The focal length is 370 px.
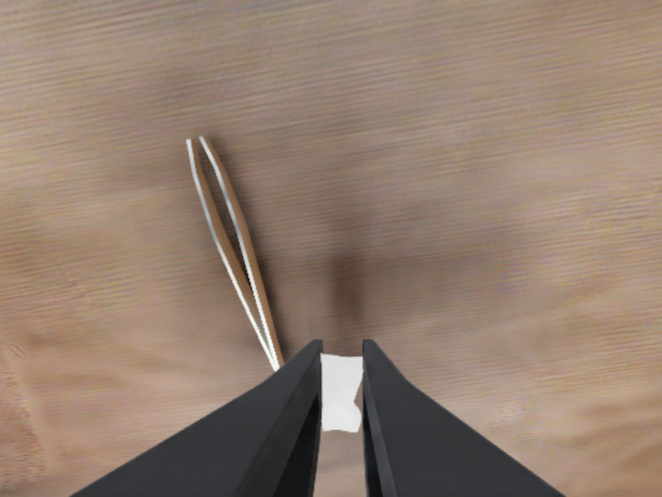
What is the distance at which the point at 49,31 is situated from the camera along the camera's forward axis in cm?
9.2

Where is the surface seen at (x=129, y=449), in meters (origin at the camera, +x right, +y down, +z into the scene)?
(-0.076, 0.076, 0.145)

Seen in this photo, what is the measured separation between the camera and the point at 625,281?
104mm

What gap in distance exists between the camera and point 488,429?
0.130 meters

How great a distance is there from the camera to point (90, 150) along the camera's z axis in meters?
0.102

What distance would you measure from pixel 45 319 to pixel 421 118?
131mm

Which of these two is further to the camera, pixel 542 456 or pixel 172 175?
pixel 542 456

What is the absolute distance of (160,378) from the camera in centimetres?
13.1

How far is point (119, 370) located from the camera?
0.131 m

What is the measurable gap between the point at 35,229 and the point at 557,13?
0.148 meters

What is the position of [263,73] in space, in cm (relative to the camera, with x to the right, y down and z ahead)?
(-1.6, -4.3, 9.1)

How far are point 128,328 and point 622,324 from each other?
0.158 m

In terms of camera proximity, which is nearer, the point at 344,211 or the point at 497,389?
the point at 344,211

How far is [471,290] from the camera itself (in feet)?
0.358

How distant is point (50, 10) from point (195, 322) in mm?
87

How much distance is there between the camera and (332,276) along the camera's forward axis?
111 millimetres

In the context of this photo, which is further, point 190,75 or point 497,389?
point 497,389
